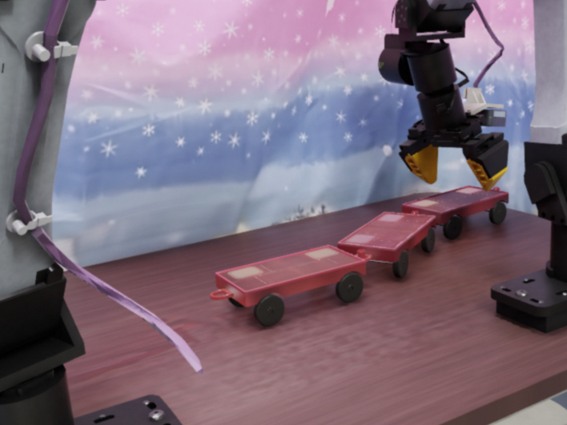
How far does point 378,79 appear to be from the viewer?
1094 millimetres

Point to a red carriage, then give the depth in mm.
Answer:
(259,277), 722 mm

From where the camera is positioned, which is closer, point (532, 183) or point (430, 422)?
point (430, 422)

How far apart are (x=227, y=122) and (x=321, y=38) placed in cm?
20.6

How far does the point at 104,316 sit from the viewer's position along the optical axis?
760 mm

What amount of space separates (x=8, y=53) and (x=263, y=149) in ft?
2.230

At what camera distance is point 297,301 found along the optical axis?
76.5 cm

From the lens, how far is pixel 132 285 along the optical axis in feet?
2.792

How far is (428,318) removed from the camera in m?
0.696

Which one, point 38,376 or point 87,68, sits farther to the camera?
point 87,68

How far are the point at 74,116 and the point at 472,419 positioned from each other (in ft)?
1.894

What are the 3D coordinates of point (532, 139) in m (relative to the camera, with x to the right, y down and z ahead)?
(0.255, -0.075, 0.698)

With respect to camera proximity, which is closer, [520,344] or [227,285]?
[520,344]

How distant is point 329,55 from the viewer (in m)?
1.043

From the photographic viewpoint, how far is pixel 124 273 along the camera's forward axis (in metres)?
0.897

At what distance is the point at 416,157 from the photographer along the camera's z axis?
982 millimetres

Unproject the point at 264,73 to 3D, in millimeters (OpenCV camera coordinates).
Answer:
(-26, -190, 934)

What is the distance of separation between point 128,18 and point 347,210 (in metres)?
0.484
